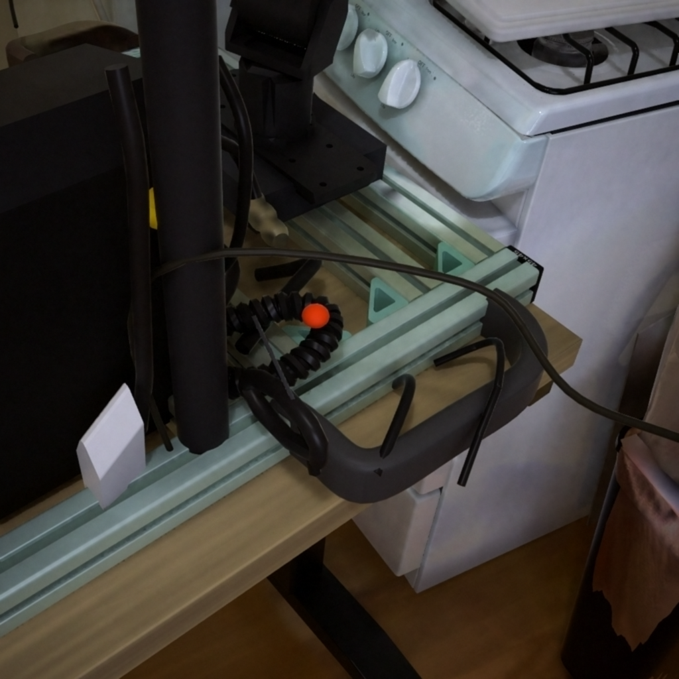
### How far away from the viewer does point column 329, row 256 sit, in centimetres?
45.0 cm

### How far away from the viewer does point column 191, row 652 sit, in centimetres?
138.7 cm

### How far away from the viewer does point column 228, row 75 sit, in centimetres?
46.7 cm

